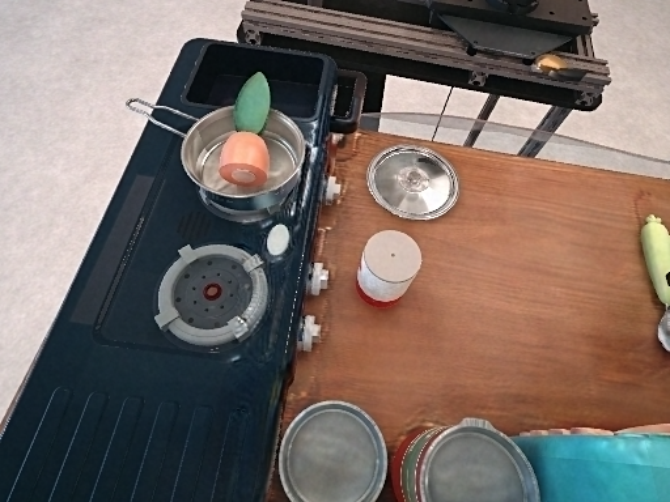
> Between the white stove button located at (x=278, y=235) and the silver lid located at (x=428, y=188), what's closest to the camera?
The white stove button is nearer.
> Between the tin can located at (x=317, y=451) and the stove knob located at (x=310, y=337), what's closest to the camera?
The tin can is nearer.
> Between the spot at pixel (x=176, y=156) and the spot at pixel (x=24, y=157), what's closest to the camera?
The spot at pixel (x=176, y=156) is nearer.
> Between the spot at pixel (x=453, y=247) and the spot at pixel (x=238, y=32), what's closest to the camera?
The spot at pixel (x=453, y=247) is nearer.
> Between the silver pan located at (x=200, y=169) and the spot at pixel (x=127, y=81), what's closest to the camera?
The silver pan located at (x=200, y=169) is nearer.
> Between the spot at pixel (x=21, y=412) and the spot at pixel (x=381, y=335), what's closest to the camera?
The spot at pixel (x=21, y=412) is nearer.
> Compute the norm of the vector from the spot at pixel (x=238, y=32) to the silver pan located at (x=200, y=169). Answer in mm.
297mm or so.
